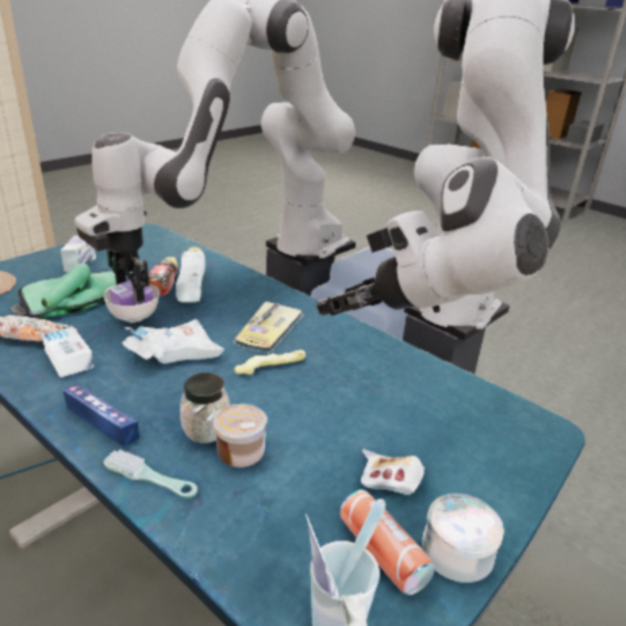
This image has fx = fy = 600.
Measure the straight-line distance from point column 422, row 603 to the razor seen at column 273, row 327. Use a full sentence.

The estimated distance from the razor seen at column 273, row 327 to point column 422, row 603 is 27.2 inches.

How far is the jar seen at column 203, row 414 from me, looking through this camera? Use a full sentence.

In camera coordinates, the jar seen at column 203, row 414 has a depth of 37.8 inches.

What's the depth to point column 208, row 590? Use a full sentence.

The distance from the camera to point column 208, row 590 comes out to 30.1 inches.

How much distance separates the camera from point column 375, row 352? Use a full sentence.

Point column 375, row 352 has a depth from the camera of 50.3 inches.

Tell me how far into the scene the razor seen at column 273, row 327 sits, measured from the camera. Use a full sentence.

In this image, the depth of the razor seen at column 273, row 327 is roughly 51.9 inches.

Distance, the white cup seen at column 354, row 606 to the jar seen at column 203, row 414? Use a full sentence.

A string stretched from the white cup seen at column 354, row 606 to the jar seen at column 203, row 414 would measure 16.4 inches.

I'm wondering how far point column 208, row 590 is from point column 404, row 538. Use a full sentence.

A straight line from point column 404, row 538 to point column 208, row 590 would be 10.3 inches long.

Does the white cup seen at column 354, row 606 lie beyond 12 inches of the camera? (yes/no)

yes

